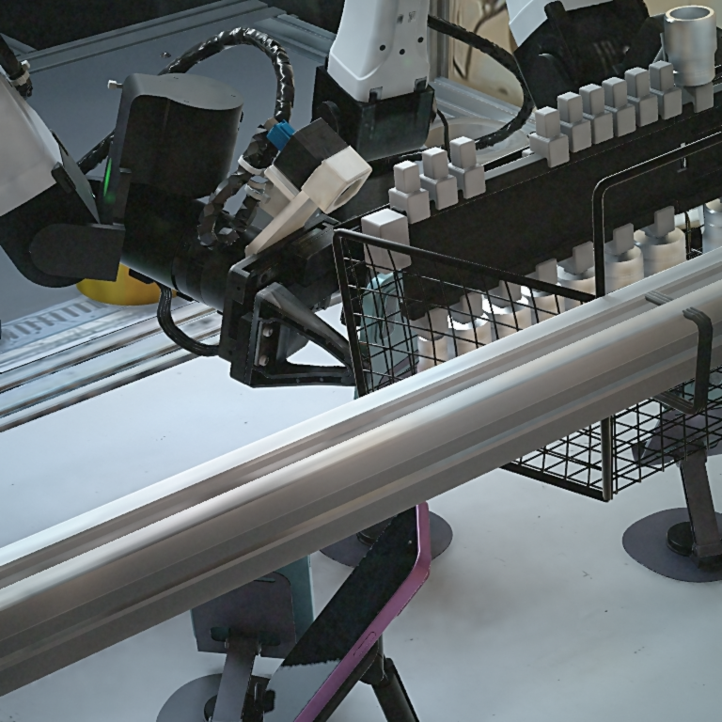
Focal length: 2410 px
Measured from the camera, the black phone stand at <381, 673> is 1.2 m away.
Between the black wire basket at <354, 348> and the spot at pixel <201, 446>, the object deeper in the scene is the spot at pixel <201, 446>.
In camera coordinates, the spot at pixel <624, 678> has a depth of 1.4 m.
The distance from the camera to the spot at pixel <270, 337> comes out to 1.4 m.
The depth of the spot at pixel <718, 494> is 1.6 m.
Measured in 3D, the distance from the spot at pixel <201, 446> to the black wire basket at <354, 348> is 0.6 m.
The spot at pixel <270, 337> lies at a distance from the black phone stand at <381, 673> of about 0.3 m.
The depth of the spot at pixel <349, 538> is 1.5 m.
